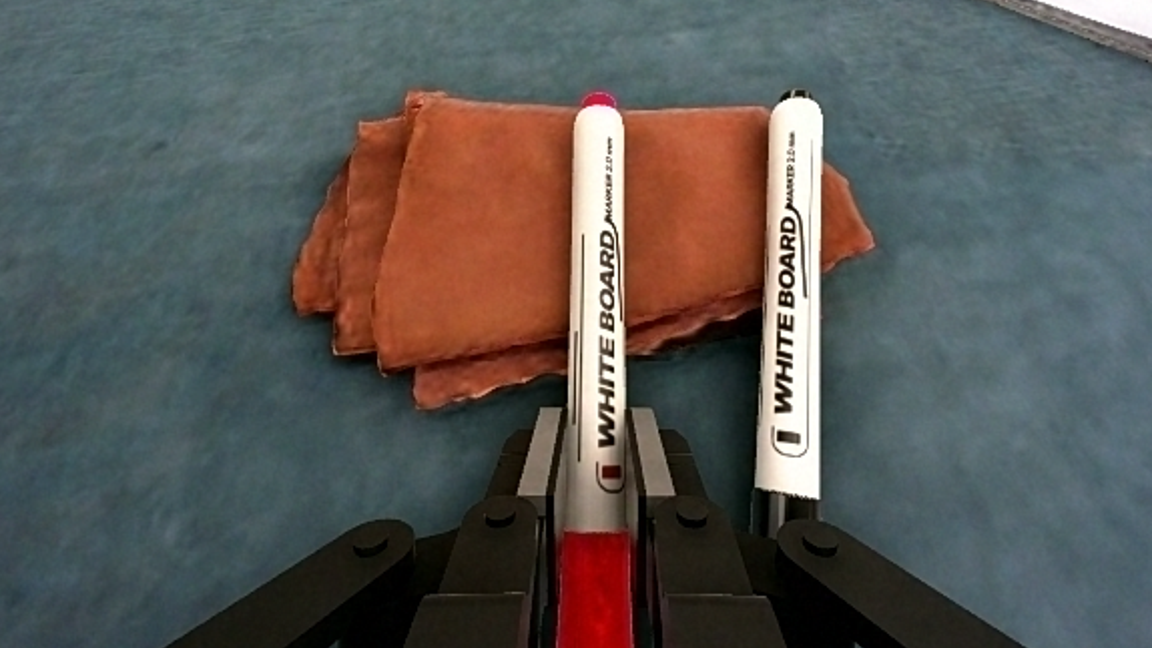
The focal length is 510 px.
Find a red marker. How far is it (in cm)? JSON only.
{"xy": [603, 297], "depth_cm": 12.8}
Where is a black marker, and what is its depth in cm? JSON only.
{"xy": [777, 396], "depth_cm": 12.4}
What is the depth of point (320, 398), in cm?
14.4
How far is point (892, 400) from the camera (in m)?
0.143
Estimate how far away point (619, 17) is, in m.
0.233
